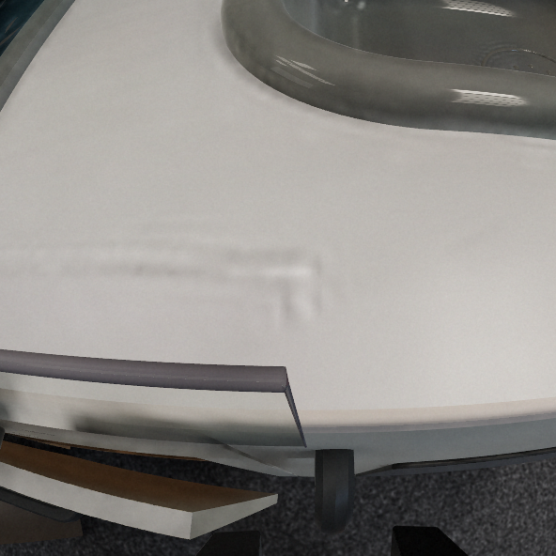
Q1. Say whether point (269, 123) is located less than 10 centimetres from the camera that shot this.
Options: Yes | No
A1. Yes

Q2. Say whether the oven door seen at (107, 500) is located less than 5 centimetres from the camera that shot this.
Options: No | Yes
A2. No

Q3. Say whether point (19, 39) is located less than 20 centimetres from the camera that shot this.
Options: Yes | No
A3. Yes

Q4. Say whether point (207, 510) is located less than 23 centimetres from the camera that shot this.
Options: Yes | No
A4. Yes

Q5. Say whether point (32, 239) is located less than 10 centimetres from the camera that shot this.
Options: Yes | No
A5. Yes

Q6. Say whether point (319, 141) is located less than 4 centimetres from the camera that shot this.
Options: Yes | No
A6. No

